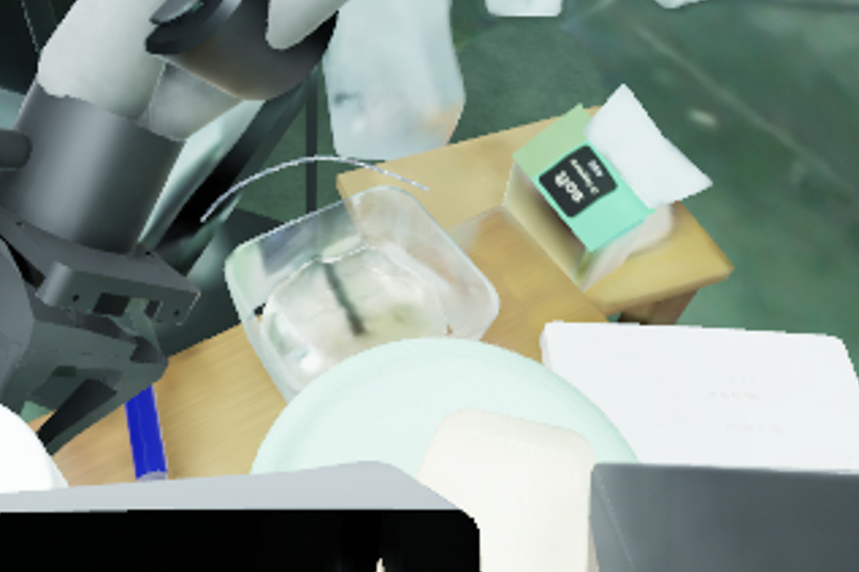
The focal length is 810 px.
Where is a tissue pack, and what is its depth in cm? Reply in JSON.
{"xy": [581, 158], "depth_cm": 66.0}
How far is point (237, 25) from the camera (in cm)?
24.0
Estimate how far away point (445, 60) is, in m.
0.844
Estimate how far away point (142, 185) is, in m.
0.279
